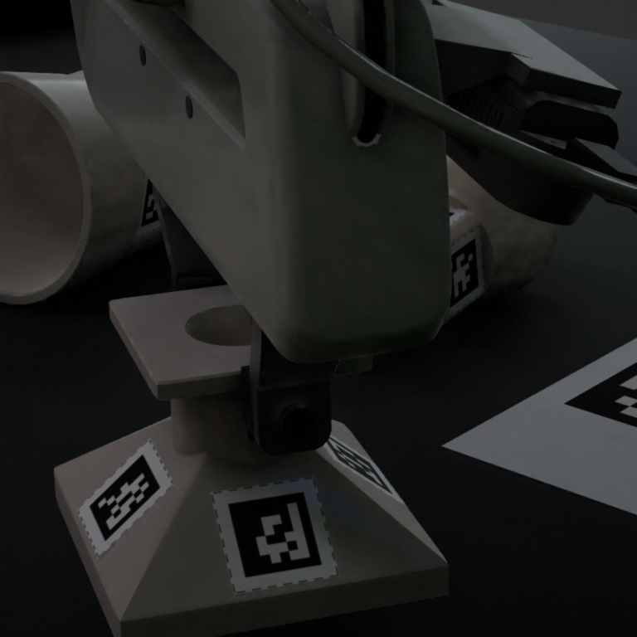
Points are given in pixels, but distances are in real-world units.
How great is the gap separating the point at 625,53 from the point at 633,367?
40.5 centimetres

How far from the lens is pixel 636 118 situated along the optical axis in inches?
38.85

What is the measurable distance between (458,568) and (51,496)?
0.424 feet

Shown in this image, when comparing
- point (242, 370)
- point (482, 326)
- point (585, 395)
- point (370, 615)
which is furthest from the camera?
point (482, 326)

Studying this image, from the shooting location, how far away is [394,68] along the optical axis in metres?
0.400

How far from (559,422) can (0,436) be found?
0.180m

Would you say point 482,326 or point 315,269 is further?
point 482,326

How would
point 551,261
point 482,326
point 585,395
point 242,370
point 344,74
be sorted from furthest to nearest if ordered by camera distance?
point 551,261, point 482,326, point 585,395, point 242,370, point 344,74

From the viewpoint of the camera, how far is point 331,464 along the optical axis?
1.731ft

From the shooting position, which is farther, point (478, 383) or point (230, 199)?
point (478, 383)

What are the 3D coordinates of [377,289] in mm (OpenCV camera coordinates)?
(12, -6, 419)

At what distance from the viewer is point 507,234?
0.745m

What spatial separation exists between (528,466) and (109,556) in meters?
0.176

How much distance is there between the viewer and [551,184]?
453 mm

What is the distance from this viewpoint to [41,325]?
764mm

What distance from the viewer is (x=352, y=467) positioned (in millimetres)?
541

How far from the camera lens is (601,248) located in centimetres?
82.9

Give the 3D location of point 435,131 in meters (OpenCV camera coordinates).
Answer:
(0.023, -0.037, 0.414)

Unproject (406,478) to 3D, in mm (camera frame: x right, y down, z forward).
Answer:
(27, 49, 647)

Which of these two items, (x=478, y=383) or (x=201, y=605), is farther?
(x=478, y=383)

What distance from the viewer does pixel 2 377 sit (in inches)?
28.40

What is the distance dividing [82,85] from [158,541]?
30.3cm

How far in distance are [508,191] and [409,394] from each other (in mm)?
252
